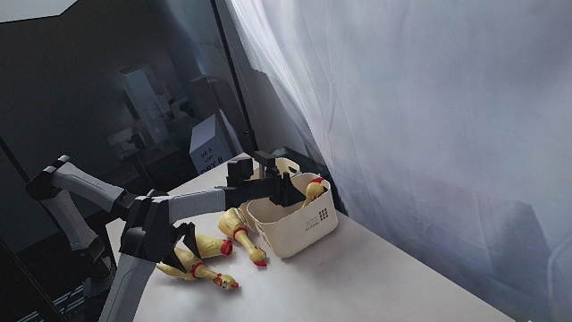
The Euclidean distance from the surface at (246,195) to the yellow rubber chicken at (233,222) measures 26.9 cm.
The surface at (117,248) and the surface at (352,271) differ in depth, and the closer of them is the surface at (352,271).
The camera depth at the yellow rubber chicken at (233,222) is 128.4 cm.
The depth of the surface at (248,280) is 113.9 cm.
The straight-line distance between the surface at (338,221) and the surface at (117,248) is 86.9 cm.
The range from the camera to the surface at (378,245) is 110.3 cm.
Along the camera's viewing axis, the surface at (338,221) is 125.3 cm out.
